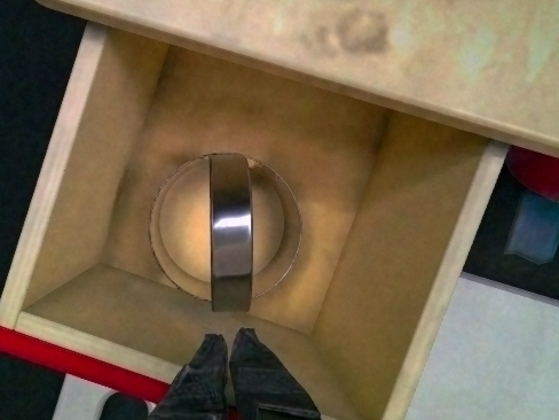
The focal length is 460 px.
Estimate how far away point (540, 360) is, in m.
0.216
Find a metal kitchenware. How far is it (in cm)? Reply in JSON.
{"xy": [225, 227], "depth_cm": 12.6}
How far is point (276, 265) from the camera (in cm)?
18.7
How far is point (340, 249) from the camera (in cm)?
20.3
